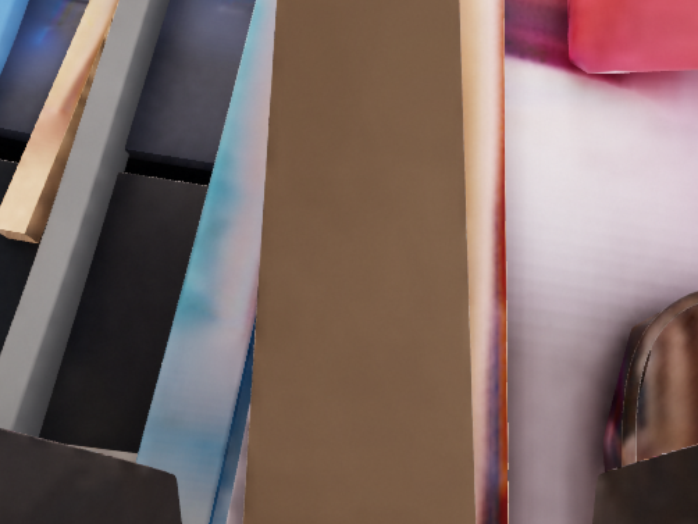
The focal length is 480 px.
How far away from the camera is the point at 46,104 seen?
424 mm

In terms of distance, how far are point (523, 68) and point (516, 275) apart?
8.0 cm

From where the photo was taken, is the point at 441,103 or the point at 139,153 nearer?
the point at 441,103

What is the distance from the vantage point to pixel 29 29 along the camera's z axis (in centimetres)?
46.9

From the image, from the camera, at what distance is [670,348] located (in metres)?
0.14

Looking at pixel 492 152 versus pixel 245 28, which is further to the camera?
pixel 245 28

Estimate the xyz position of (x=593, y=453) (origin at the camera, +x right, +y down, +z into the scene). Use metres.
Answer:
(0.078, 0.061, 0.145)

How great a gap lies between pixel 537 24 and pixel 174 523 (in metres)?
0.20

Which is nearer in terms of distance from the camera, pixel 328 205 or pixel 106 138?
pixel 328 205

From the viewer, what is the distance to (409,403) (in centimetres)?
11.9

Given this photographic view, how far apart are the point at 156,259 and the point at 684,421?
38.8 centimetres

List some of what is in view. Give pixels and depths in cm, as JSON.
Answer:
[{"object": "brown rectangular block", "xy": [352, 185], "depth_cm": 13.2}]

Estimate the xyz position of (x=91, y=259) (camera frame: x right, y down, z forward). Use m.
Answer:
(-0.207, -0.002, 0.419)

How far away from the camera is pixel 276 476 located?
11.6 cm

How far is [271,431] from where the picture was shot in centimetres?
11.8

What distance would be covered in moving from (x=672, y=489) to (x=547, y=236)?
116mm

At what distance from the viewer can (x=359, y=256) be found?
0.418ft

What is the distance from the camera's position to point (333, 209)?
0.13 metres
